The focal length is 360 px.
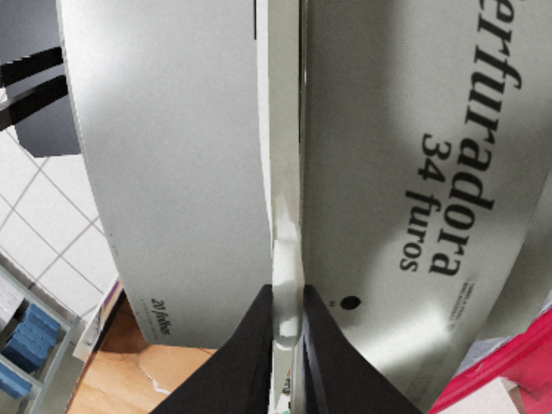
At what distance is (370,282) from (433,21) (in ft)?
0.453

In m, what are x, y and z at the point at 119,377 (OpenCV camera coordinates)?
(-0.275, 0.301, 0.540)

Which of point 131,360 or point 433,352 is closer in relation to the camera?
point 433,352

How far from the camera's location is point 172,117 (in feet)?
0.782

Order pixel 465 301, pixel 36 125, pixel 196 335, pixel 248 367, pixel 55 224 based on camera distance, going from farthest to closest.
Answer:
pixel 55 224 > pixel 36 125 > pixel 196 335 > pixel 465 301 > pixel 248 367

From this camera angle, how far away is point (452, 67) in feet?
0.425

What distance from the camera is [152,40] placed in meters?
0.209

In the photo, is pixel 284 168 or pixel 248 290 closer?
pixel 284 168

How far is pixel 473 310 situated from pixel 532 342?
0.408 m

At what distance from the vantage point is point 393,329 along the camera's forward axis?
216 millimetres

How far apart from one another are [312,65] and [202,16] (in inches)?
4.43

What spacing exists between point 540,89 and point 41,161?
5.640 ft

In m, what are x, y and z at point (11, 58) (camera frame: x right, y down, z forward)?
(-0.894, -0.494, 0.897)

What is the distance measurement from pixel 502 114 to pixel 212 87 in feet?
0.577

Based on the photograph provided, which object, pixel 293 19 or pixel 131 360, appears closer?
pixel 293 19

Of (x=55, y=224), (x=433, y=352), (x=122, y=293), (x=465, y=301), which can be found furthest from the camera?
(x=55, y=224)

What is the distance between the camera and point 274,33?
0.082 meters

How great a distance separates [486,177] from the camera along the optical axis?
0.513ft

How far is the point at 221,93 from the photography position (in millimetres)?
229

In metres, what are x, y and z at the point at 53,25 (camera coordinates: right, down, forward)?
(-0.688, -0.553, 0.855)

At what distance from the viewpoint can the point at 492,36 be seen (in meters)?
0.120

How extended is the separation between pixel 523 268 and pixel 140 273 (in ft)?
1.257

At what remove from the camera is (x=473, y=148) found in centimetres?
14.9
